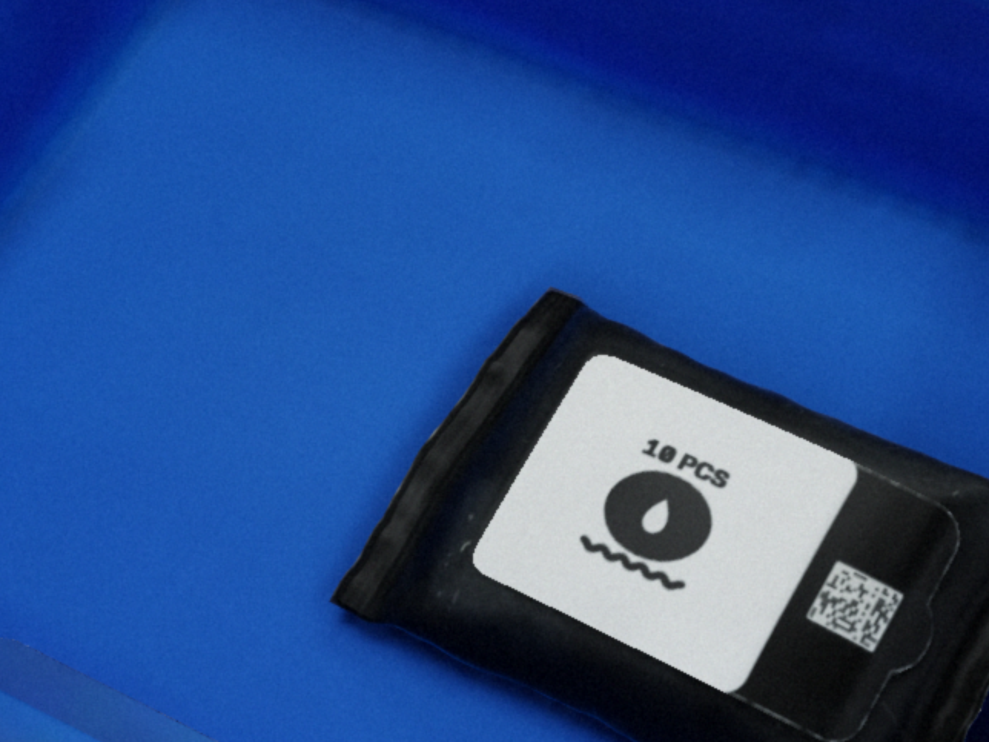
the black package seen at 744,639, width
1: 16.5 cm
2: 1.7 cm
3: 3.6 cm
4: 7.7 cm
4

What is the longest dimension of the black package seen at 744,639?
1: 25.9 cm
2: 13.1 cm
2

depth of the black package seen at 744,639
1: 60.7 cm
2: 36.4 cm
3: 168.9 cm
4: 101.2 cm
2

